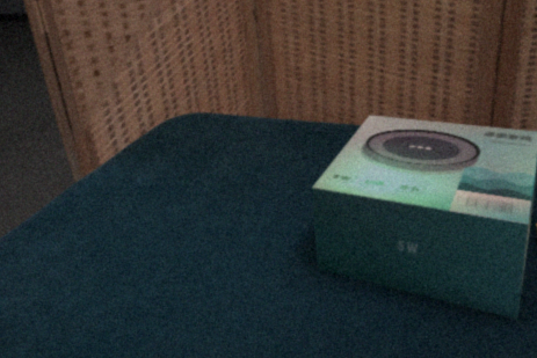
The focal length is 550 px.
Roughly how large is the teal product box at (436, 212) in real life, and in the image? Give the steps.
True size ≈ 16.3 cm
Opposite edges: (312, 196), (529, 225)
Size in the image = √((529 − 312)² + (225 − 196)²) = 219 px
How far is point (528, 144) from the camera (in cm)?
49.3
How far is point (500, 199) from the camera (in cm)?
41.6
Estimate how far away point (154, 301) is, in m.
0.467
